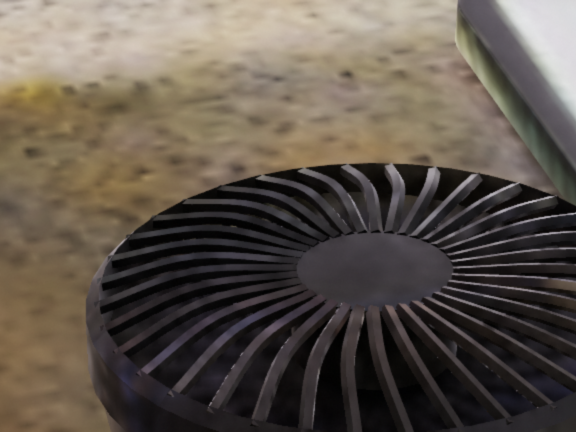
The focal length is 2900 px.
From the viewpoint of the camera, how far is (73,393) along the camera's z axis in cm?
111.2

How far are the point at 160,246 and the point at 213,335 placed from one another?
3.8 centimetres

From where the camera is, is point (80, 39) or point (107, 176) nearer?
point (107, 176)

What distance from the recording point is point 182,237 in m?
1.069

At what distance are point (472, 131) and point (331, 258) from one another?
9.47 inches

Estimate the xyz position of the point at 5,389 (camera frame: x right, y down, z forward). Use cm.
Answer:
(-10.8, 6.7, 111.3)

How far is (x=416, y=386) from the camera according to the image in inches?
40.71

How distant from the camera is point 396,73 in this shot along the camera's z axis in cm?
130.5

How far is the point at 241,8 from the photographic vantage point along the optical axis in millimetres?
1347

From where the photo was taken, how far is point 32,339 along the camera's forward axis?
44.84 inches

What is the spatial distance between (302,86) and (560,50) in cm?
11.7

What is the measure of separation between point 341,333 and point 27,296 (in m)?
0.190

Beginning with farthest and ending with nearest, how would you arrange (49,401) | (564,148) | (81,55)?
(81,55) > (564,148) > (49,401)

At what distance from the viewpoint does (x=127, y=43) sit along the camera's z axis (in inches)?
51.94

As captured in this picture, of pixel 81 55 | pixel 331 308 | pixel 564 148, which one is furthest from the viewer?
pixel 81 55

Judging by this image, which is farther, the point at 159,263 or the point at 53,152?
the point at 53,152

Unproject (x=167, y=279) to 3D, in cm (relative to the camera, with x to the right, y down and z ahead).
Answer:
(-4.3, 2.3, 103.4)

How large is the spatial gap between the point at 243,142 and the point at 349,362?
0.293 meters

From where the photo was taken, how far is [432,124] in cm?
127.2

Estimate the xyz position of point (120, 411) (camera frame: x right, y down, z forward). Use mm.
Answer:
(-58, 68, 1003)

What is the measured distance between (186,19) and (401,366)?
0.357 meters

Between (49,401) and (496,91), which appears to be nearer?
(49,401)

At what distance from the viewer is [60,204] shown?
1214mm
